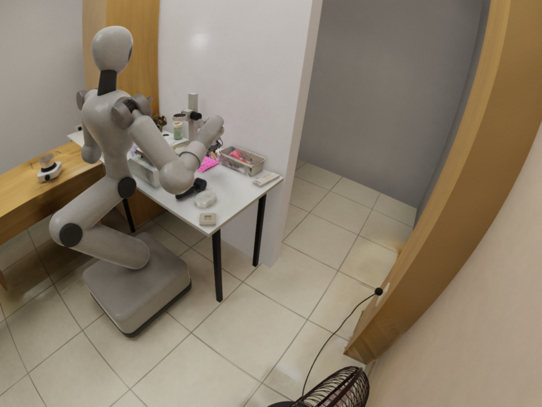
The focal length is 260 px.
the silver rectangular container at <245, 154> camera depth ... 59.6 inches
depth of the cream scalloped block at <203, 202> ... 44.6 inches
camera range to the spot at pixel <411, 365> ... 29.6 inches
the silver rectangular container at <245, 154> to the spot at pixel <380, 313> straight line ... 43.9 inches
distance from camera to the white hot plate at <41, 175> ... 44.2 inches
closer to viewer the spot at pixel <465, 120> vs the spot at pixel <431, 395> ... the spot at pixel <431, 395>
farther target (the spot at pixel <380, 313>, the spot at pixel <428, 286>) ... the spot at pixel <380, 313>
